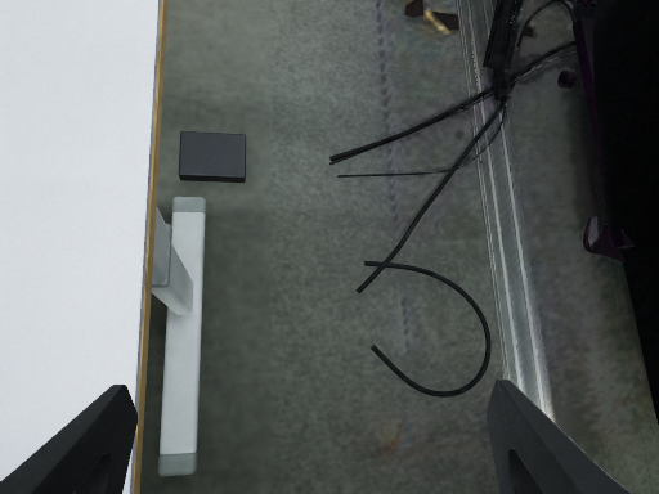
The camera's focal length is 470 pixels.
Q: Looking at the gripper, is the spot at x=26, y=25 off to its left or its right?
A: Confirmed: left.
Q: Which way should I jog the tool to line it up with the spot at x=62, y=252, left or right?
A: left
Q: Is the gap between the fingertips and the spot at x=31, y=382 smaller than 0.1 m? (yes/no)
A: No.
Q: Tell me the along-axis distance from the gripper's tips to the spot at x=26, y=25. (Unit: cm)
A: 21.4 cm forward.
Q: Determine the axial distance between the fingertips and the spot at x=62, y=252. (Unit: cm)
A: Still 11.8 cm.
